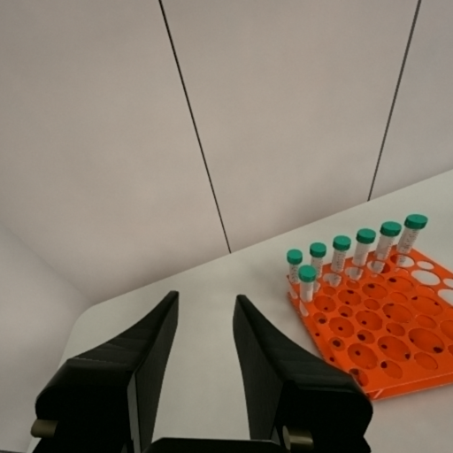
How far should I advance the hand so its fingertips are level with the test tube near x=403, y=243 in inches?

7.5 inches.

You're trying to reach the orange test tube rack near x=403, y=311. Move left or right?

Right.

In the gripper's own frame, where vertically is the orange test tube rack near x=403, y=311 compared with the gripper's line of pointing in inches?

4.6 inches down.

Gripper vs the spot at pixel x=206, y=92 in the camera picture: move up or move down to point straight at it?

Up.

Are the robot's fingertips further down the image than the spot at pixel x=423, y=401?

No.

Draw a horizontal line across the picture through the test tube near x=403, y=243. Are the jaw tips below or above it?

Below.

